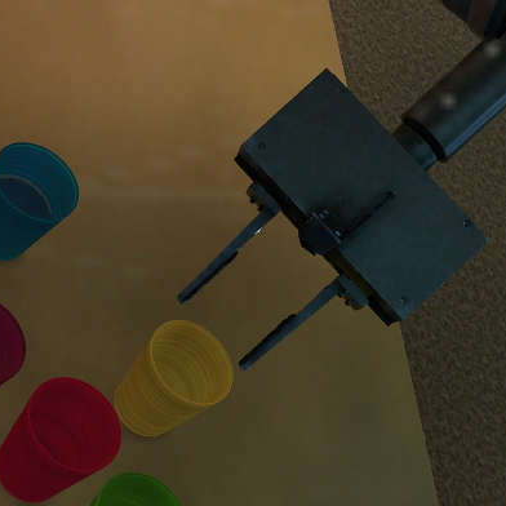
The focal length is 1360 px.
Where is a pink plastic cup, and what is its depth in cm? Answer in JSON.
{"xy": [66, 436], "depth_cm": 104.2}
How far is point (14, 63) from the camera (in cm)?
128.1
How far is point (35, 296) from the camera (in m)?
1.140
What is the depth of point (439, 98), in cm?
95.4
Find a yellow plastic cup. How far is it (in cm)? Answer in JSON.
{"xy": [185, 389], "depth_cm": 113.0}
